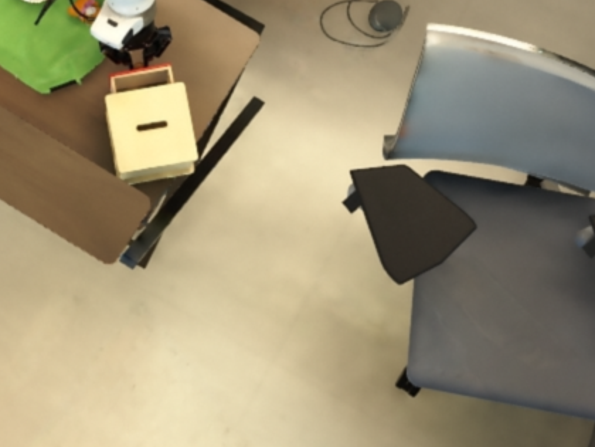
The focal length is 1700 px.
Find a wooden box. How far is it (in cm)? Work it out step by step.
Pixel: (138, 102)
Edges: (139, 62), (159, 178)
Span in pixels = sqrt((159 - 139)**2 + (178 - 62)**2) = 118 px
True span ~ 22.1 cm
Depth = focal length * true span / span in pixels = 1700 * 22.1 / 118 = 318.4 cm
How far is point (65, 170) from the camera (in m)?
3.081
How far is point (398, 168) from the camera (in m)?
3.227
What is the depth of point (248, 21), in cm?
392.4
